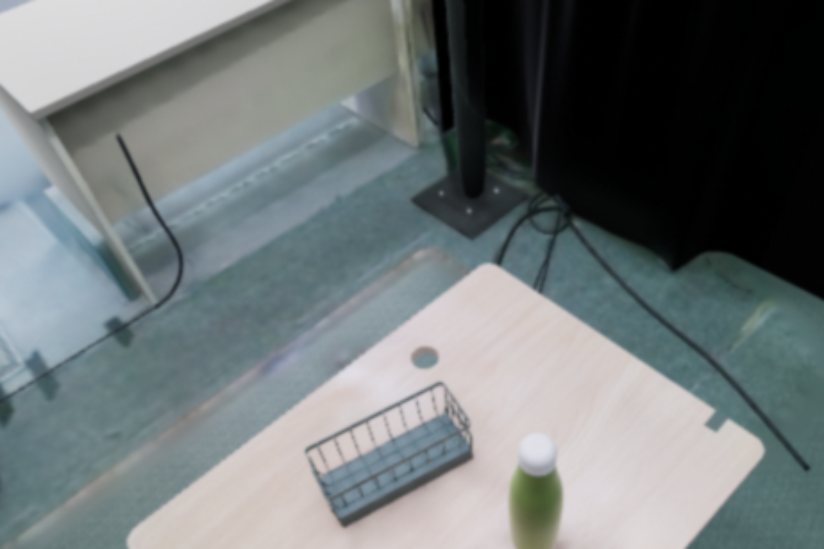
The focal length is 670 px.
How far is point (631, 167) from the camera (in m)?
2.071
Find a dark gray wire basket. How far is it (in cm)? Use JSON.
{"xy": [431, 460], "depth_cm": 101.9}
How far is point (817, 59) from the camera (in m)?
1.648
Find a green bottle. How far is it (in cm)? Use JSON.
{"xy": [526, 514], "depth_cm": 82.0}
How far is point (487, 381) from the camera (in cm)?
114.1
